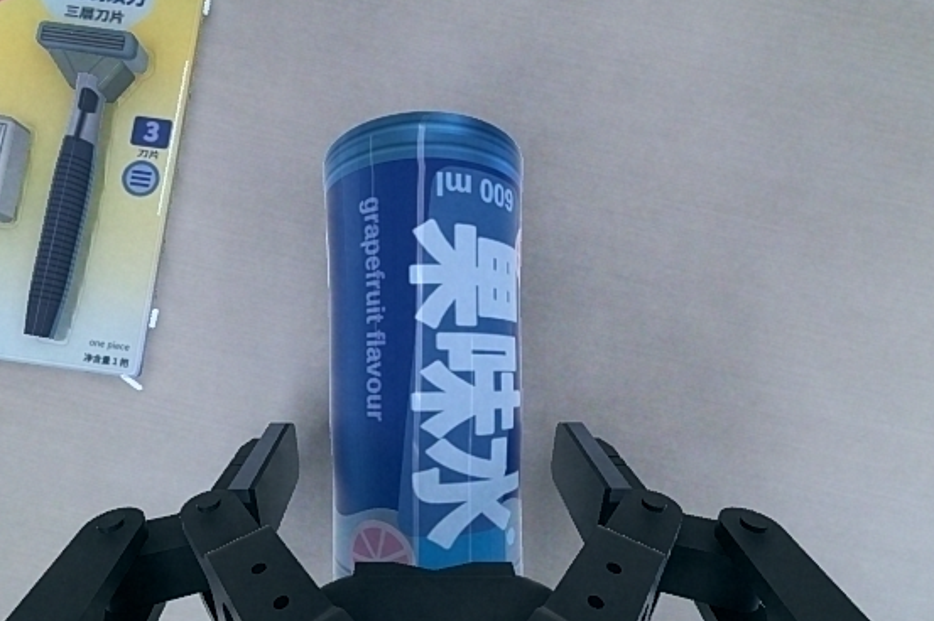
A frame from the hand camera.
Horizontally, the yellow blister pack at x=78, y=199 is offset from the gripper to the left.
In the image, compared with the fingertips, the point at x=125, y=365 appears higher.
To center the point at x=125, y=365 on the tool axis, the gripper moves 0.122 m to the left and 0.013 m up.
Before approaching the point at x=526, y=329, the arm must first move 0.043 m to the right and 0.026 m up.
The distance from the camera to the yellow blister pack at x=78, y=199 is 0.173 m.
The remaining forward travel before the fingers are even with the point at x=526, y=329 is 0.044 m.
